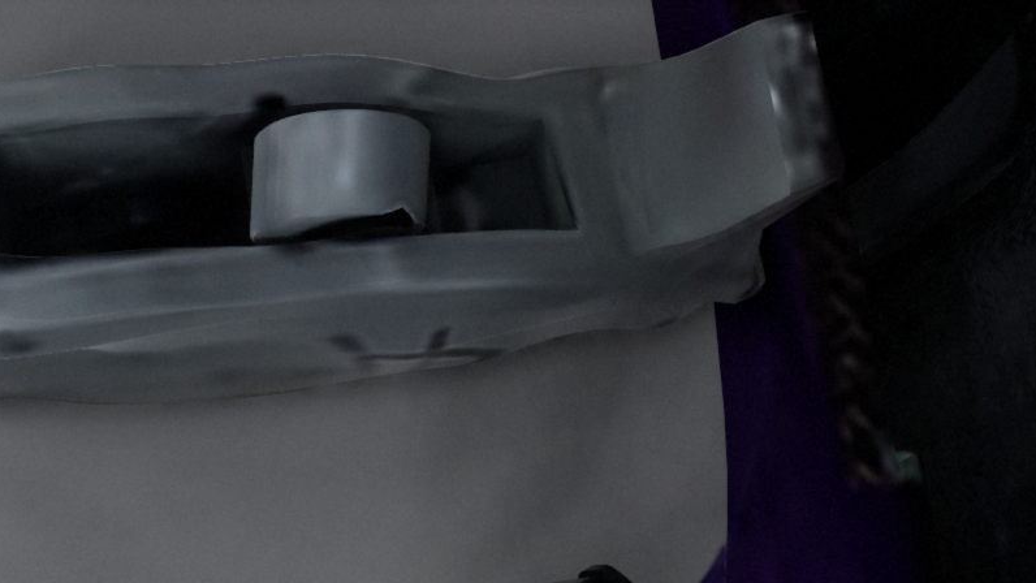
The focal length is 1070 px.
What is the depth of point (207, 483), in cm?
30.7
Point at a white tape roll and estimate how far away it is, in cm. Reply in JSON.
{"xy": [327, 184], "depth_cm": 22.8}
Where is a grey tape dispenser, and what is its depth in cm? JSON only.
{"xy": [137, 296], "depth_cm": 22.8}
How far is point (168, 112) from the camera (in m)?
0.234
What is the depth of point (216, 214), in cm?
29.1
